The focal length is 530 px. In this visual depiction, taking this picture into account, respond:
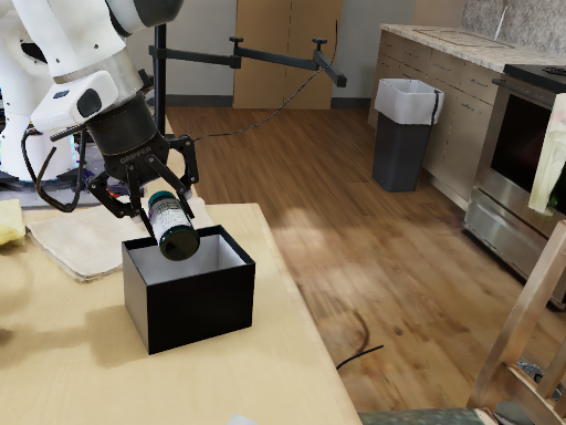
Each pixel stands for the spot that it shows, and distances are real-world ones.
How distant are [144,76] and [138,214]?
17.7 centimetres

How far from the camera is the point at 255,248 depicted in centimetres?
97.1

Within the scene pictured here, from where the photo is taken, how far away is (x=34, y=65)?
3.545 ft

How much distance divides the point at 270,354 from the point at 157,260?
21.6 centimetres

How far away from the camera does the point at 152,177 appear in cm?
65.9

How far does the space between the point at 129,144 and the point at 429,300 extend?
1.858 m

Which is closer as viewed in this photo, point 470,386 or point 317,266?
point 470,386

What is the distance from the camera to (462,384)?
1798 mm

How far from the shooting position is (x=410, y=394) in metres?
1.737

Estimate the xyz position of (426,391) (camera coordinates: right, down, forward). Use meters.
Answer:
(0.473, 0.589, 1.756)

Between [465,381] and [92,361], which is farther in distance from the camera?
[465,381]

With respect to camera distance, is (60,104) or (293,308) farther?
(293,308)

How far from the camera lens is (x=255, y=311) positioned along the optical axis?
0.802 metres

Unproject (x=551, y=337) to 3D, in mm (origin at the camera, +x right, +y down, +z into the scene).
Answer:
(1045, 485, 2073)

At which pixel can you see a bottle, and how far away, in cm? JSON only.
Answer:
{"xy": [179, 241], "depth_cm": 65.5}

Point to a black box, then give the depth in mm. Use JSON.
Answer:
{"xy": [164, 310], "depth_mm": 679}

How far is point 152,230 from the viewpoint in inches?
26.92

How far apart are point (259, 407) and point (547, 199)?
191.7 cm

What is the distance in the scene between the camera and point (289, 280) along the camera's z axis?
0.885 meters
